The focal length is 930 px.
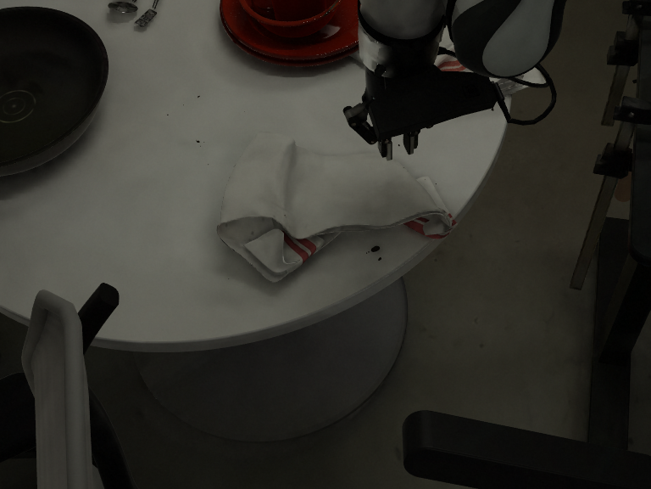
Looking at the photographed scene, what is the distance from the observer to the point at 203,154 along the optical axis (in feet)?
4.270

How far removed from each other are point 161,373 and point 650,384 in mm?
988

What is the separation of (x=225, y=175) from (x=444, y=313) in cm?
83.2

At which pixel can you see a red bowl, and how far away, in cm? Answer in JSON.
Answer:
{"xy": [306, 26], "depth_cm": 134.8}

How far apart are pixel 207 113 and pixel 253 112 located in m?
0.068

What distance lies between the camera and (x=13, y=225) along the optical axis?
125.8 cm

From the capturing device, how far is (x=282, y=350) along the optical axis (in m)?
1.922

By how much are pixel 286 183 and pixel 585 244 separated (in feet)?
1.573

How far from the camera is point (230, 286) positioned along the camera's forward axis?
1177 mm

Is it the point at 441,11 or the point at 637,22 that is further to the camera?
the point at 637,22

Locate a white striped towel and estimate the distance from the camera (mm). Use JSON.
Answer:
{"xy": [351, 199], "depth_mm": 1212}

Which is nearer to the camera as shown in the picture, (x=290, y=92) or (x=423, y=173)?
(x=423, y=173)

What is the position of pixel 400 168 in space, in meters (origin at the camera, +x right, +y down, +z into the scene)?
(0.100, -0.101, 1.242)

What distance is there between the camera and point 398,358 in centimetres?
192.2

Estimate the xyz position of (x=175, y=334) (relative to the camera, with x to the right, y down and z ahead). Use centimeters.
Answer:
(-18.5, 11.0, 114.5)

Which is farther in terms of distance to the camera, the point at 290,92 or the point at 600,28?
the point at 600,28

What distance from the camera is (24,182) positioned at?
4.263 feet

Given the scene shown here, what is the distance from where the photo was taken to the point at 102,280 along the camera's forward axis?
1.197 m

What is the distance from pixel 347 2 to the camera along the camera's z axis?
143.5cm
